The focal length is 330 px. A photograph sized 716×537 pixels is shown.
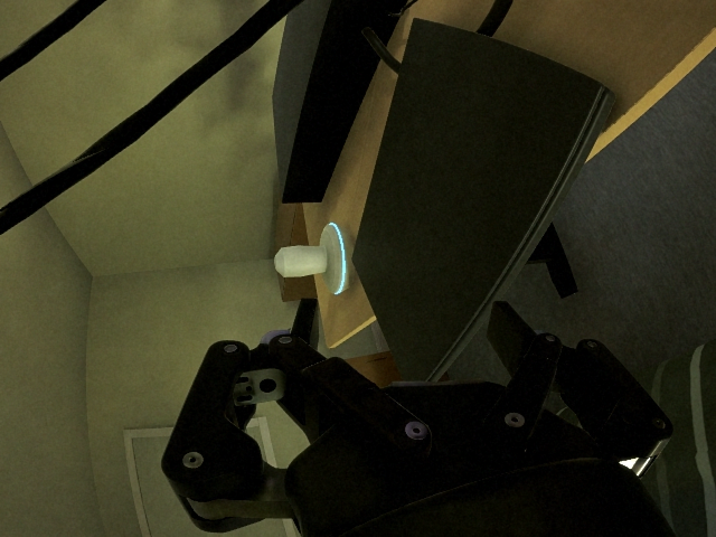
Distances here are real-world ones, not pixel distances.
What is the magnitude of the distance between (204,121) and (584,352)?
1.77 meters

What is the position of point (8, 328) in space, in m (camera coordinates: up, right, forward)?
(-0.302, -1.763, 0.978)

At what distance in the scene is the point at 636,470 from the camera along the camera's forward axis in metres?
0.06

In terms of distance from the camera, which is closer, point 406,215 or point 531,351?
point 531,351

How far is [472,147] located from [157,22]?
1460 mm

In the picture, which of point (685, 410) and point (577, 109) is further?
point (685, 410)

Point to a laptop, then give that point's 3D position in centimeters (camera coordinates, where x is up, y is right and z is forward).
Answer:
(452,184), at (6.8, 7.6, 25.3)

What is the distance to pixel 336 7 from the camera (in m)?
0.30

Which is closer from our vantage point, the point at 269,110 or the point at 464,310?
the point at 464,310

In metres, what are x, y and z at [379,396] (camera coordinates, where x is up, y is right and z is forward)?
(-0.031, 0.005, 0.076)

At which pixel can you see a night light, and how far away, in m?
[286,263], 0.531 m

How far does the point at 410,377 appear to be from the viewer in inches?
13.61

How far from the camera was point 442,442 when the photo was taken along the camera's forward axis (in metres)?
0.07

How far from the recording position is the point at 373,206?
0.40 meters

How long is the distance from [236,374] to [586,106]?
0.20 meters

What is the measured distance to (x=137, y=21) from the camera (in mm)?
868

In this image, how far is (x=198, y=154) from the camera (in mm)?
1605

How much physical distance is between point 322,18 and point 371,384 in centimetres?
41.9

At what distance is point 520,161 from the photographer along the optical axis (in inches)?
7.22
